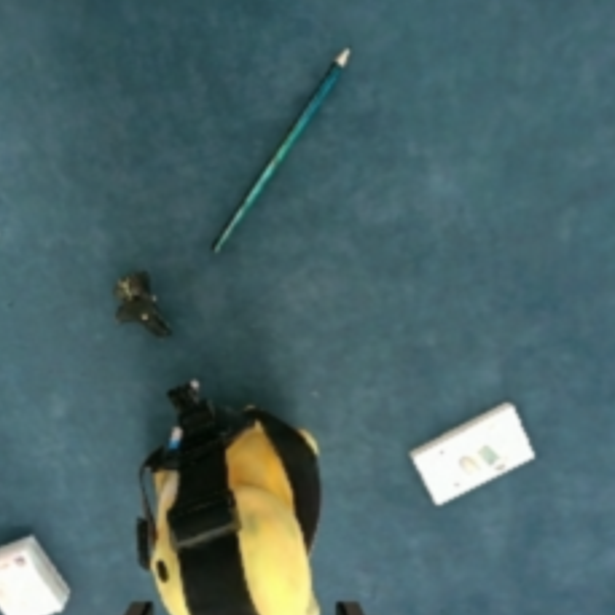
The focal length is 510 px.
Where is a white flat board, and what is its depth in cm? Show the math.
Location: (455, 449)
Edges: (421, 478), (523, 427)
Size in the image = sqrt((523 - 421)**2 + (478 - 427)**2) = 114 px
Actual size ~ 10.2 cm
Depth = focal length * actual size / size in the image = 510 * 10.2 / 114 = 45.6 cm
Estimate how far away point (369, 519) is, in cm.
49.2
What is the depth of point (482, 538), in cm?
50.9
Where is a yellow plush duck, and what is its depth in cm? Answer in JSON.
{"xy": [288, 578], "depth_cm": 28.0}
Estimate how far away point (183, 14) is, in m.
0.348
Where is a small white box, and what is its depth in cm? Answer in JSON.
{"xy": [17, 570], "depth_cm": 45.2}
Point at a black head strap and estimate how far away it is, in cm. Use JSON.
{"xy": [200, 433], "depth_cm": 36.7}
